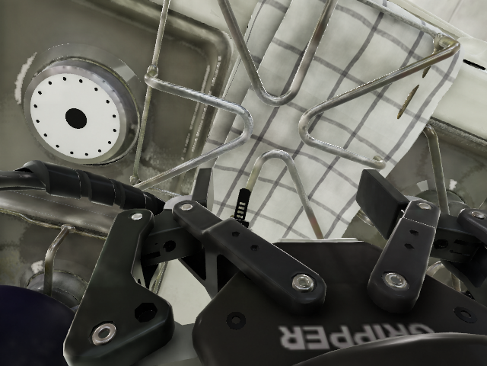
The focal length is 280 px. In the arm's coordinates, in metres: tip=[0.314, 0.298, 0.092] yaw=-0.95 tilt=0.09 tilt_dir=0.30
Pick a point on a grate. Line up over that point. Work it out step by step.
Grate: pixel (435, 59)
Where the gripper would land: (263, 138)
Offset right in the image ≈ 0.113 m
Offset up in the image ≈ 0.068 m
Image right, in the arm's axes = (cos(yaw), sin(yaw)) = (cos(-0.95), sin(-0.95)) = (0.582, -0.813)
Image up, in the arm's axes = (-sin(yaw), cos(yaw)) = (0.813, 0.582)
Move = offset right × image right + offset up × image up = 0.113 × (0.582, -0.813) + 0.068 × (0.813, 0.582) = (0.121, -0.052) m
Target = tip + move = (0.314, 0.298) + (0.121, -0.052) = (0.435, 0.246) m
Distance to move = √(0.121² + (-0.052)²) = 0.132 m
Lined up before moving (within 0.02 m)? 0.132 ≥ 0.02, so no
